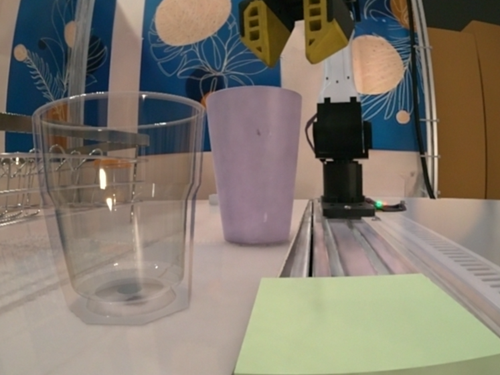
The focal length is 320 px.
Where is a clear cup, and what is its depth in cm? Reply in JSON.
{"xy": [144, 226], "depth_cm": 11.8}
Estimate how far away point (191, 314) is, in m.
0.136
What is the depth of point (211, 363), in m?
0.097
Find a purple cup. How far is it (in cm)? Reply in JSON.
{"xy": [237, 136], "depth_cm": 24.8}
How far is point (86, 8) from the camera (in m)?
0.826
